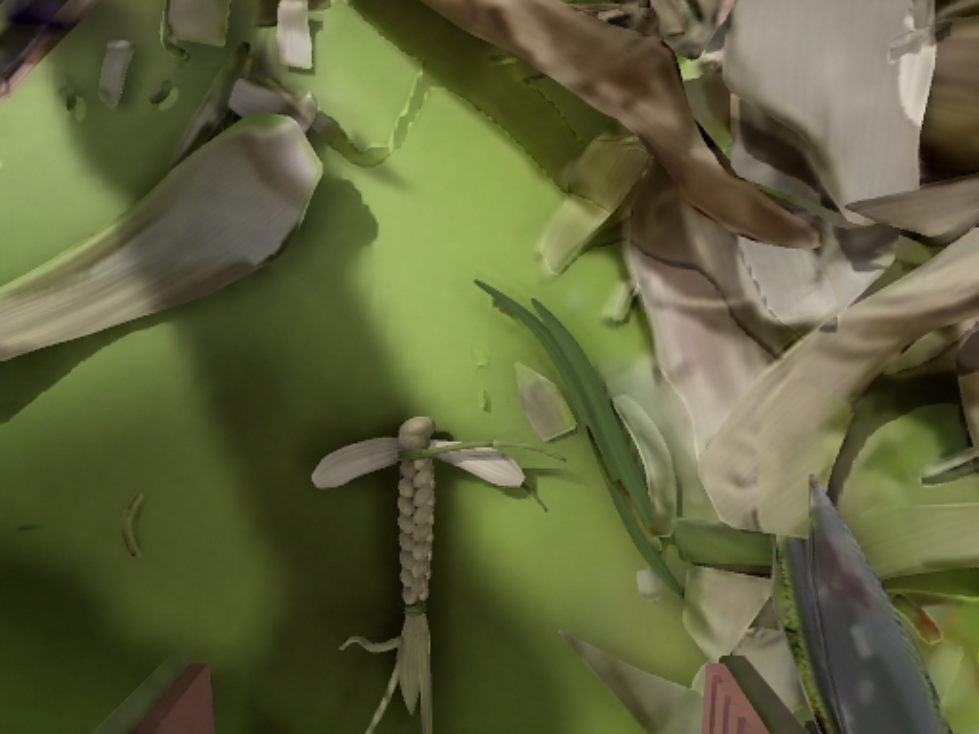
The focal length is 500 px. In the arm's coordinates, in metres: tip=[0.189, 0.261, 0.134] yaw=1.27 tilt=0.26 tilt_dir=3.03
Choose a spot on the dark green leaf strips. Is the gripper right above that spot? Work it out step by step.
Dark green leaf strips: at (584, 381)
Where the gripper would land: (479, 581)
Error right in the image: about 0.030 m
Error up in the image: about 0.058 m
Image right, in the arm's axes = (cos(yaw), sin(yaw)) = (cos(1.27), sin(1.27)) = (0.296, 0.955)
Image up, in the arm's axes = (-sin(yaw), cos(yaw)) = (-0.955, 0.296)
Move = error right * image right + error up * image up = 0.030 * (0.296, 0.955) + 0.058 * (-0.955, 0.296) = (-0.047, 0.046) m
New position = tip + move = (0.189, 0.261) + (-0.047, 0.046) = (0.142, 0.307) m
Length of the move = sqrt((-0.047)^2 + 0.046^2) = 0.066 m
Lined up (within 0.02 m)? 0.066 >= 0.02, so no
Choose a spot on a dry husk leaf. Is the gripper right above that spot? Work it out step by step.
Dry husk leaf: at (817, 83)
Where the gripper would land: (479, 581)
Error right in the image: about 0.089 m
Error up in the image: about 0.131 m
Image right, in the arm's axes = (cos(yaw), sin(yaw)) = (cos(1.27), sin(1.27)) = (0.296, 0.955)
Image up, in the arm's axes = (-sin(yaw), cos(yaw)) = (-0.955, 0.296)
Move = error right * image right + error up * image up = 0.089 * (0.296, 0.955) + 0.131 * (-0.955, 0.296) = (-0.099, 0.124) m
New position = tip + move = (0.189, 0.261) + (-0.099, 0.124) = (0.090, 0.385) m
Length of the move = sqrt((-0.099)^2 + 0.124^2) = 0.159 m
Lined up (within 0.02 m)? 0.159 >= 0.02, so no
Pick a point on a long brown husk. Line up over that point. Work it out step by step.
Long brown husk: at (628, 88)
Where the gripper would land: (479, 581)
Error right in the image: about 0.038 m
Error up in the image: about 0.122 m
Image right, in the arm's axes = (cos(yaw), sin(yaw)) = (cos(1.27), sin(1.27)) = (0.296, 0.955)
Image up, in the arm's axes = (-sin(yaw), cos(yaw)) = (-0.955, 0.296)
Move = error right * image right + error up * image up = 0.038 * (0.296, 0.955) + 0.122 * (-0.955, 0.296) = (-0.105, 0.072) m
New position = tip + move = (0.189, 0.261) + (-0.105, 0.072) = (0.084, 0.333) m
Length of the move = sqrt((-0.105)^2 + 0.072^2) = 0.127 m
Lined up to begin with (within 0.02 m)? 0.127 >= 0.02, so no
